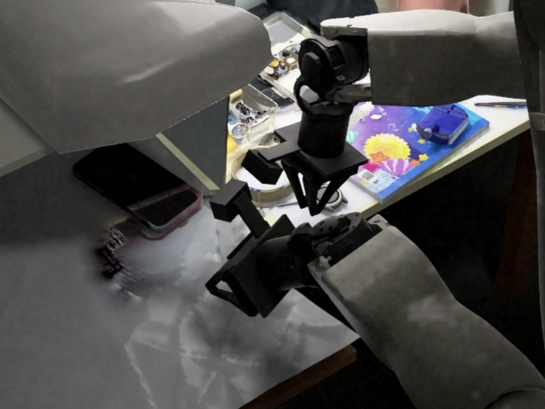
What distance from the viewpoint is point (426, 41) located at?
1.66m

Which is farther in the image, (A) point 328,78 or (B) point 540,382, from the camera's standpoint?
(A) point 328,78

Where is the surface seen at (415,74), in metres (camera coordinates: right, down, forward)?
(0.160, -0.145, 1.674)

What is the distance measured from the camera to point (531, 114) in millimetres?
1105

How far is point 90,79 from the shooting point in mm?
1601

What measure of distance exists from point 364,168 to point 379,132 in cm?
7.3

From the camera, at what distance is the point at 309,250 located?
159.7 centimetres

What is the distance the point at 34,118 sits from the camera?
1651 mm

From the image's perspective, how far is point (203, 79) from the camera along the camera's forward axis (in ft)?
5.41

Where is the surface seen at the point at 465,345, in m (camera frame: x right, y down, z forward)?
(0.169, 0.124, 1.318)

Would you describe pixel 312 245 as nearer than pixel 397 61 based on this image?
Yes

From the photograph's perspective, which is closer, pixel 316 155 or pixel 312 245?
pixel 312 245

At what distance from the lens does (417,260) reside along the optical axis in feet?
4.68

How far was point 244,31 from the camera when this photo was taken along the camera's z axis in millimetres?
1672

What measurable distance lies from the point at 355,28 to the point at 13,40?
380mm

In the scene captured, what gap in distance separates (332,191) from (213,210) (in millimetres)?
266

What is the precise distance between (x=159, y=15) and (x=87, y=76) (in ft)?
0.38
